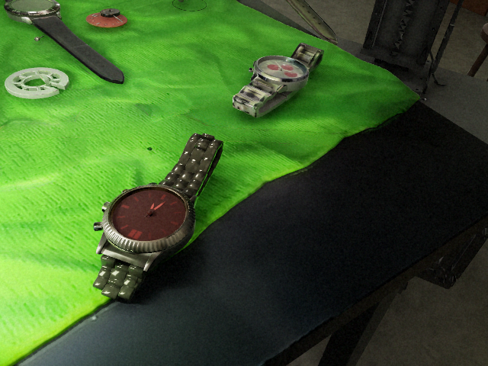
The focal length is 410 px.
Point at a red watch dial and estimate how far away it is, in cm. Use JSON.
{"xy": [99, 20], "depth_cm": 35.9}
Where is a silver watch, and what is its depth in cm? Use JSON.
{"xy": [277, 87], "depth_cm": 29.0}
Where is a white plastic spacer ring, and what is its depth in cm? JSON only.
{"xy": [27, 92], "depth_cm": 26.2}
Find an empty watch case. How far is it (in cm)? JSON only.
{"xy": [49, 26], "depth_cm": 33.3}
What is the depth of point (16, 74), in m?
0.276
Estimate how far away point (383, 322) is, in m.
0.929
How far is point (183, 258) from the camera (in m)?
0.189
